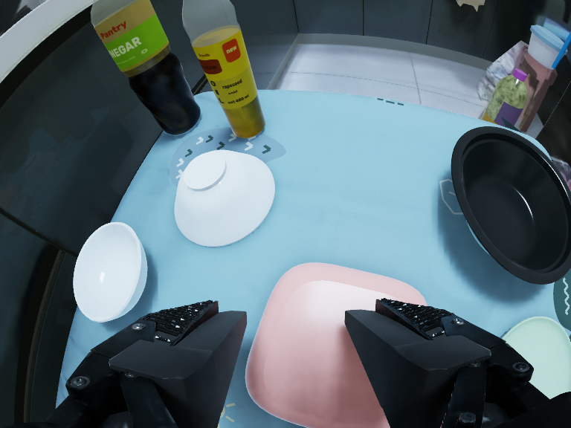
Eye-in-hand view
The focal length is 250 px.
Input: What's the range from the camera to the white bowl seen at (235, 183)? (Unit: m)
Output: About 0.211 m
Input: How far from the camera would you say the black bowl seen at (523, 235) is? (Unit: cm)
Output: About 17.2 cm
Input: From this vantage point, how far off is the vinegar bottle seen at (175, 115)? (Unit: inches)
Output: About 11.1 in
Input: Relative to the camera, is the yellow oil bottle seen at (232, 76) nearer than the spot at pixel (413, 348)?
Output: No
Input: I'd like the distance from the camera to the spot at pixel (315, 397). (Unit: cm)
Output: About 13.2 cm
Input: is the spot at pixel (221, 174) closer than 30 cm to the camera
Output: Yes
